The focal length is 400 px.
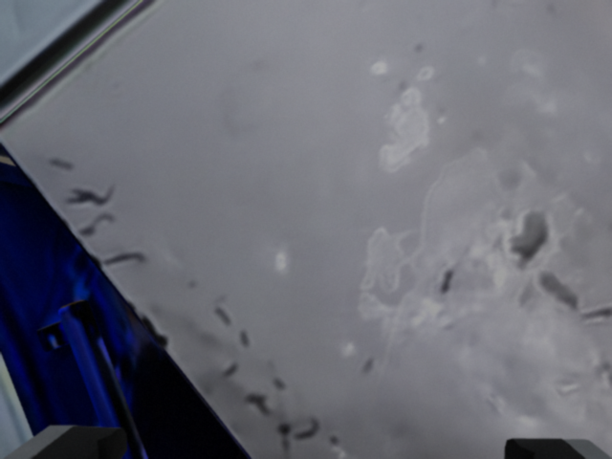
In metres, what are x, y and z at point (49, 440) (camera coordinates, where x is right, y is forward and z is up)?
(-0.048, 0.076, -0.040)

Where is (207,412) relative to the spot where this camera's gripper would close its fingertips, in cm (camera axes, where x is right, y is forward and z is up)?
(-8.8, 27.4, -11.4)

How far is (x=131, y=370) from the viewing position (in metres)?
0.27

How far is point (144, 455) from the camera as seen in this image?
7.97 inches

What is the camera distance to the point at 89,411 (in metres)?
0.21

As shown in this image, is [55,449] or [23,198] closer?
[55,449]

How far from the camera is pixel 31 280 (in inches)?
8.17

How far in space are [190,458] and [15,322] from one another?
0.571 ft

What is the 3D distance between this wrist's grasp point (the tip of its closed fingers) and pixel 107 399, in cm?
15.1

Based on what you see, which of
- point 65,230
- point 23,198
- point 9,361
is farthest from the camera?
point 65,230

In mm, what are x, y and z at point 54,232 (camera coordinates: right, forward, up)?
(-151, 242, -2)

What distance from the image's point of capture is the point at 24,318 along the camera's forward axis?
0.634ft

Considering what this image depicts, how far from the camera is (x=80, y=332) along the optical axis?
0.642 feet

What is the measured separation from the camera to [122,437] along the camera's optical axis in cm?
8.3

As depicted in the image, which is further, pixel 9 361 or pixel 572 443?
pixel 9 361

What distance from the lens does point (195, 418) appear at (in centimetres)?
33.0

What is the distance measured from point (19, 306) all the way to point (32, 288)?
0.01 m

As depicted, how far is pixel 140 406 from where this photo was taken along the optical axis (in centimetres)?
25.9

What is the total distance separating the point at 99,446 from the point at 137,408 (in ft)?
0.67

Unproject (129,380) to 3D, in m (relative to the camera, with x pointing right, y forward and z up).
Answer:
(-0.113, 0.259, -0.097)

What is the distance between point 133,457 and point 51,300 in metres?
0.09

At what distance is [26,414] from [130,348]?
101 mm

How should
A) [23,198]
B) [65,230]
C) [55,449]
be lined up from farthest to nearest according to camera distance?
[65,230] → [23,198] → [55,449]

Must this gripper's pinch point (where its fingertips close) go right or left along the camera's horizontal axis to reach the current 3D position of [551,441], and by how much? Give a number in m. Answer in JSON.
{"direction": "right", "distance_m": 0.046}

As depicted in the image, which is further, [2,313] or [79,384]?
[79,384]

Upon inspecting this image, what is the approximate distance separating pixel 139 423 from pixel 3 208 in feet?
0.48

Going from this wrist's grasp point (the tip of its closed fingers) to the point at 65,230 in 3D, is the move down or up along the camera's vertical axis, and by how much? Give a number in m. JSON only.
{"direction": "up", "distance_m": 0.048}
